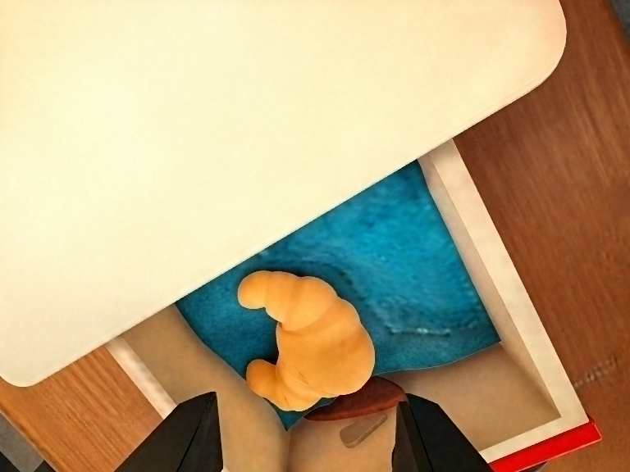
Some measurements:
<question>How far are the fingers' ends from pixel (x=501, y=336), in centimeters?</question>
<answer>8.2 centimetres</answer>
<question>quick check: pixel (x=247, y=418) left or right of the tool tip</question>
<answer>Left</answer>
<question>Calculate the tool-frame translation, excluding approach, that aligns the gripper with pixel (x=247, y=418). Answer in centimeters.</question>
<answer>Left 2.5 centimetres and down 3.1 centimetres</answer>
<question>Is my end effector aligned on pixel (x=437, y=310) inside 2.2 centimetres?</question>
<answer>No</answer>
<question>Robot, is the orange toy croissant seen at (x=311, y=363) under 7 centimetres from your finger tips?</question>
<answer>Yes</answer>
